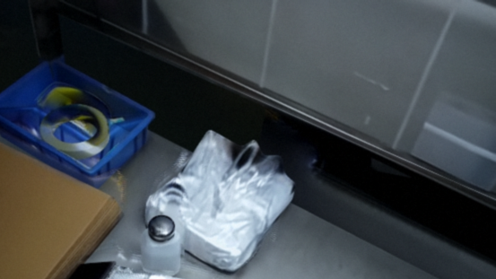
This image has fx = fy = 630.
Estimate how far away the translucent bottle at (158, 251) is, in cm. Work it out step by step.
Real size ≈ 5.9 cm
Edges: (140, 251), (180, 253)
Apparent size = √((180 − 140)² + (253 − 251)²) = 40 px
Distance from the camera = focal length × real size ÷ apparent size = 630 × 5.9 ÷ 40 = 92.9 cm
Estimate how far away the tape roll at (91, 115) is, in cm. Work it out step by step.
Real size ≈ 12.3 cm
Edges: (49, 112), (105, 146)
Apparent size = √((105 − 49)² + (146 − 112)²) = 66 px
Distance from the camera = focal length × real size ÷ apparent size = 630 × 12.3 ÷ 66 = 117.4 cm
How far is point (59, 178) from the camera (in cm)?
103.5
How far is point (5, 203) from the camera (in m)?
1.001
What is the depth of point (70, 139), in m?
1.155
